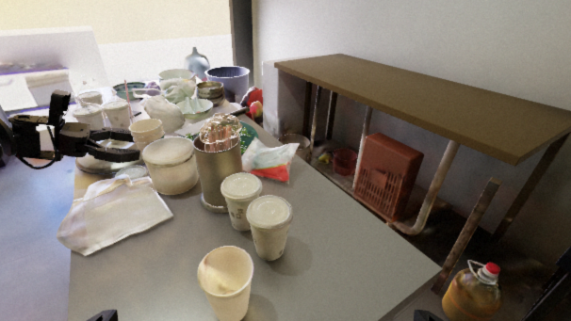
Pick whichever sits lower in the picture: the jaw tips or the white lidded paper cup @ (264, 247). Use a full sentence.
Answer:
In the picture, the jaw tips appear lower than the white lidded paper cup @ (264, 247).
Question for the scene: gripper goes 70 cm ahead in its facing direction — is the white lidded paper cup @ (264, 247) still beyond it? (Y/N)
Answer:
N
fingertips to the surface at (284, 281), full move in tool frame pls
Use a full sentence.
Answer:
Measured from the fingertips in the gripper frame, the surface at (284, 281) lies 2.7 cm right, 22.1 cm down and 31.8 cm forward.
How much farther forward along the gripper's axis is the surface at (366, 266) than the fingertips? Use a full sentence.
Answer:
In the gripper's forward direction, the gap from the tips to the surface at (366, 266) measures 34.5 cm.
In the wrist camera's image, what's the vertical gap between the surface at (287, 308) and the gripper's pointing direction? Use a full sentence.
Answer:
The gripper's vertical error to the surface at (287, 308), expressed in its own frame, is 23.8 cm down.
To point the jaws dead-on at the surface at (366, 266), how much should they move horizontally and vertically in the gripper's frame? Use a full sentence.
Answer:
To center the surface at (366, 266) on the tool axis, the gripper moves 17.9 cm right and 21.1 cm down.
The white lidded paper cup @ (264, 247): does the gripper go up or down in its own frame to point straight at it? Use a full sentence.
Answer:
To aim directly at the white lidded paper cup @ (264, 247), the end effector must shift, in its own frame, down.
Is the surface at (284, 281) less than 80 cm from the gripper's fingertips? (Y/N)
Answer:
Y
